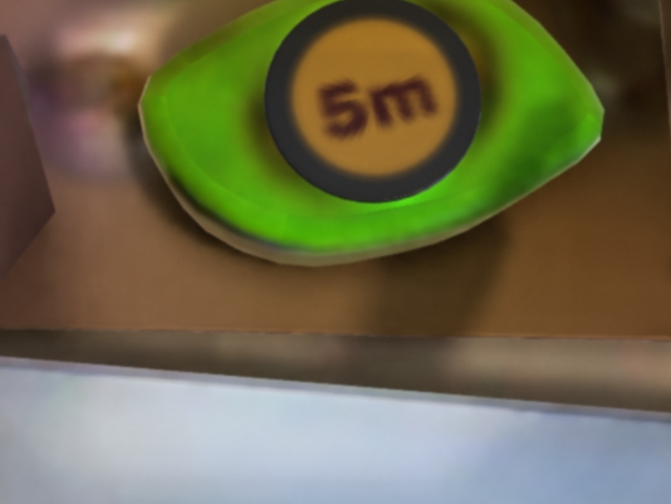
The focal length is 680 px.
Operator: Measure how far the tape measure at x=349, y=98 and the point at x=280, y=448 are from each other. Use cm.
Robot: Best guess: 5.7 cm.
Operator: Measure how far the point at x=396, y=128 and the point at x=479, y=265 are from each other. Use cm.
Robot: Best guess: 3.9 cm.
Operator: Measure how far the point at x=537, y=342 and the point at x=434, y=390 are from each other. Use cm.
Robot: Best guess: 2.3 cm.
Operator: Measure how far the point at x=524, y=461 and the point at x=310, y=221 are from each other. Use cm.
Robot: Best guess: 4.8 cm.
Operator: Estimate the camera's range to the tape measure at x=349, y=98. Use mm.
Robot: Around 108 mm.
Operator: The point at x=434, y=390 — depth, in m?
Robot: 0.134 m from the camera.
